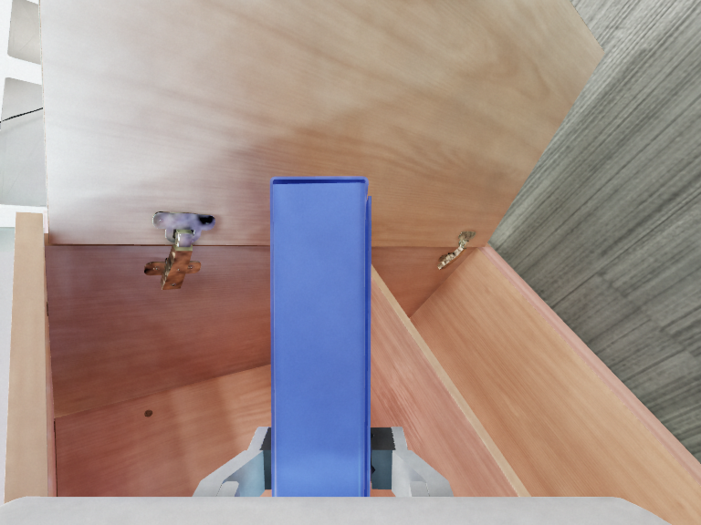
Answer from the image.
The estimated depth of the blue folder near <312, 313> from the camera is 130mm.
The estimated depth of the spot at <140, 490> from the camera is 512mm.
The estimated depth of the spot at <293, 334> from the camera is 130mm.
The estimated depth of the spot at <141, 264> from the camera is 385mm.
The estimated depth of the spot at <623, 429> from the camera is 632mm.
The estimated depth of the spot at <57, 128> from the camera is 270mm.
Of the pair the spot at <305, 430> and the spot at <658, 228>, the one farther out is the spot at <658, 228>.
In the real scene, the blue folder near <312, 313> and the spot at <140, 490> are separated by 587mm, point to point.
